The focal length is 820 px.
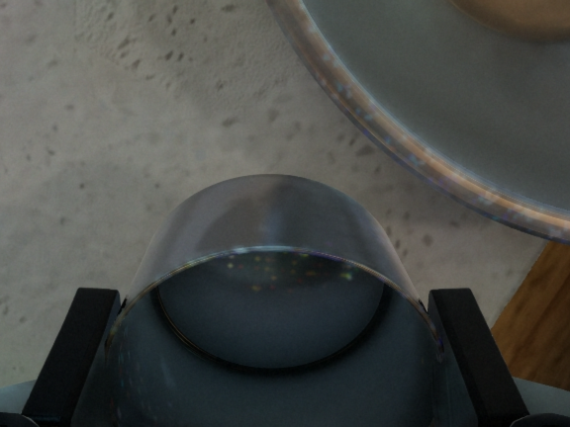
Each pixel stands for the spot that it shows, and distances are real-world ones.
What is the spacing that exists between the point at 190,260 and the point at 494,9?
6.52 inches

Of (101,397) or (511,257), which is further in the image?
(511,257)

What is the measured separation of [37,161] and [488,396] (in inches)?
7.24

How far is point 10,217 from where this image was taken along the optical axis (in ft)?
0.843

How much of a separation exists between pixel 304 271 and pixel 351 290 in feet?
0.033

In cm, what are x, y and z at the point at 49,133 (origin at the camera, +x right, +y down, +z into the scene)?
(-7.3, -2.5, 25.3)

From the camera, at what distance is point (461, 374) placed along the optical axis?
11.4 cm

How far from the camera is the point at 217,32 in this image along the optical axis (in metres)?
0.249

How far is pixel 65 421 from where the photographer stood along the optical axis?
0.103 m

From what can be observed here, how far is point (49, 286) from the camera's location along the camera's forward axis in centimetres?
26.0

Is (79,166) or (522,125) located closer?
(522,125)

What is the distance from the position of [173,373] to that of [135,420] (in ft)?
0.061

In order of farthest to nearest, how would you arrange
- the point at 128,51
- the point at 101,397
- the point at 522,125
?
the point at 128,51 → the point at 522,125 → the point at 101,397

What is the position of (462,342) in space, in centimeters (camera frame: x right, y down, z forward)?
(2.6, 1.9, 12.1)

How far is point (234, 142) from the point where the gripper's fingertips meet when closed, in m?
0.118

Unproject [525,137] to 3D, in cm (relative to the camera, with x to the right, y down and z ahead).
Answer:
(6.6, -2.1, 22.5)

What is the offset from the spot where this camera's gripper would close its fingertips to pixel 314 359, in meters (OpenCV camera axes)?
(0.008, 0.009, 0.021)

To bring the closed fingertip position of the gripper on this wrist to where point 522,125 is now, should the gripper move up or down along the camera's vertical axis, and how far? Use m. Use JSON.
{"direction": "up", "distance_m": 0.045}

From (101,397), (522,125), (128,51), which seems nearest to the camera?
(101,397)

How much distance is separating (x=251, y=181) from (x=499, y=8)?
139 millimetres

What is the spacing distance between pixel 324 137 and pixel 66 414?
163 millimetres

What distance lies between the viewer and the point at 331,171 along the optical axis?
255 millimetres

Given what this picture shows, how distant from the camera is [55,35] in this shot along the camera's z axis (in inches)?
9.79

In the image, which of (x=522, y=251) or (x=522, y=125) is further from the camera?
(x=522, y=251)

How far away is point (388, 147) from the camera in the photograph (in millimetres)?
176

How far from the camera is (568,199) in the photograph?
7.60 inches

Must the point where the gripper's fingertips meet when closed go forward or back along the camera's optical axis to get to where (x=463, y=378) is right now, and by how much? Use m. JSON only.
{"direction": "back", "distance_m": 0.032}
